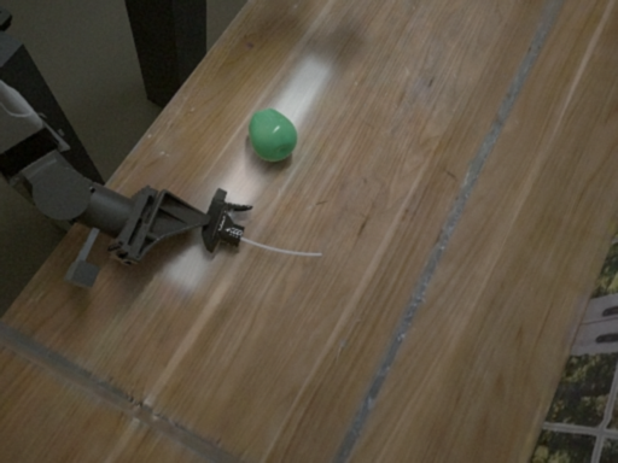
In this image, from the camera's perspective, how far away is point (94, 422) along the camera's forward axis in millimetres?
647

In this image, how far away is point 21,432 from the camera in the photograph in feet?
2.063

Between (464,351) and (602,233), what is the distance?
0.335 meters

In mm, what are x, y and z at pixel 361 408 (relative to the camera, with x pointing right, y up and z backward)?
(74, -250, -715)

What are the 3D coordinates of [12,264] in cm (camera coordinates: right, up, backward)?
(-86.8, -9.7, -148.2)

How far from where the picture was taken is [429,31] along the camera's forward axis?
895 mm

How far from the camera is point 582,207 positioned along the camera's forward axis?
2.842 feet

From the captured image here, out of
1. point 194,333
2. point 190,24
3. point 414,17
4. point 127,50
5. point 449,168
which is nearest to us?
point 194,333

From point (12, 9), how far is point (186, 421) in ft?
5.338

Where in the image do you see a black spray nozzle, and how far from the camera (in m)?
(220,229), 0.706 m

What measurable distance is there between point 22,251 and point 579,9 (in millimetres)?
1545

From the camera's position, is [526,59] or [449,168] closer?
[449,168]

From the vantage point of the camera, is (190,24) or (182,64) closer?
(190,24)

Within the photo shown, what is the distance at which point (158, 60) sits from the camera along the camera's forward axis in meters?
1.400

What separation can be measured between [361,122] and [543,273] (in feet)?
1.262

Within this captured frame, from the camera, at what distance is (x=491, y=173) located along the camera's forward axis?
2.785 feet

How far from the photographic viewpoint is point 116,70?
5.536 feet

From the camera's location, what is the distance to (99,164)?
63.03 inches

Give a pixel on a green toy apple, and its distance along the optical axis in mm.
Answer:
(272,124), 718 mm
